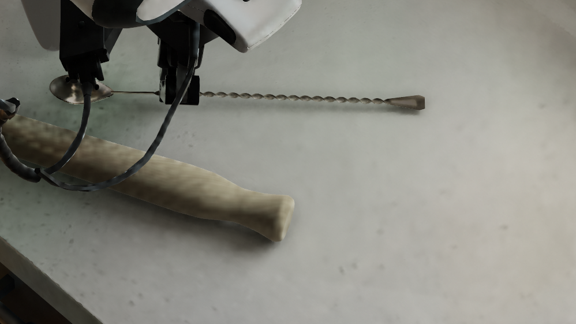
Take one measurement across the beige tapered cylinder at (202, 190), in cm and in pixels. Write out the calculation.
Physical span ≈ 3.8 cm
Edge pixels: (195, 216), (209, 170)
Span in the image = √((209 − 195)² + (216 − 170)²) = 48 px
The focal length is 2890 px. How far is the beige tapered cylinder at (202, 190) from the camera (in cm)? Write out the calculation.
Distance from the camera = focal length × physical span / span in the image = 2890 × 3.8 / 48 = 228.8 cm
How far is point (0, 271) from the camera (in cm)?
235.6
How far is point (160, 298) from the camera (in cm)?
224.9
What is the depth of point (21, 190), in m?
2.309
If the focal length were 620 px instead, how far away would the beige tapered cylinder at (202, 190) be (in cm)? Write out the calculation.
Distance from the camera = focal length × physical span / span in the image = 620 × 3.8 / 48 = 49.1 cm
